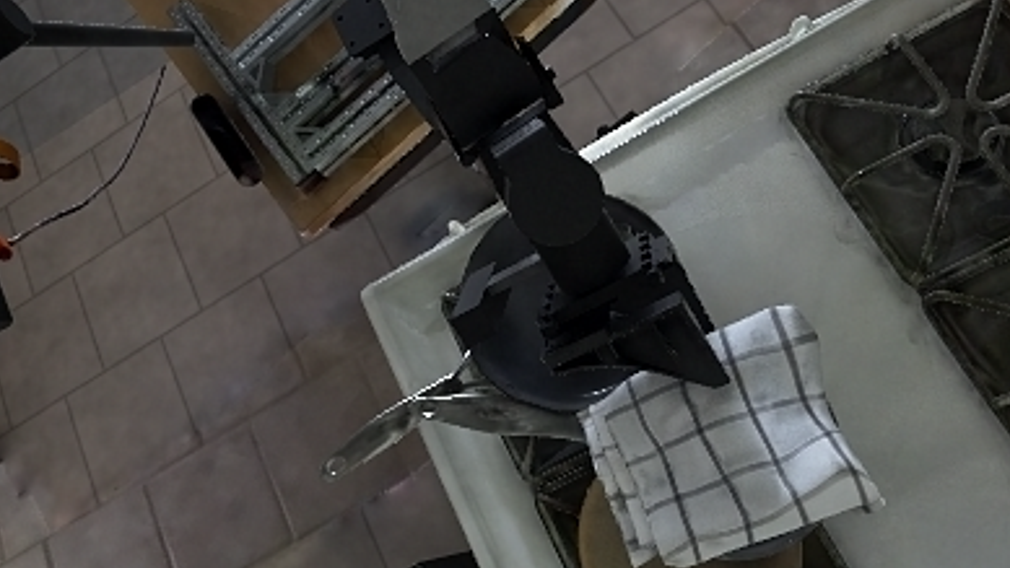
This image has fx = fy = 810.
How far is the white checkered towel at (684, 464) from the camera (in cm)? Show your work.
True size ~ 16.8 cm
Edge pixels: (607, 496), (827, 407)
Apparent size = sqrt((827 - 607)**2 + (496 - 407)**2) = 237 px
Distance from the camera = focal length * true size / apparent size = 810 * 16.8 / 237 = 57.4 cm
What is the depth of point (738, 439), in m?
0.564
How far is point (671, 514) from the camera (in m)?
0.576
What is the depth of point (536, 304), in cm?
78.1
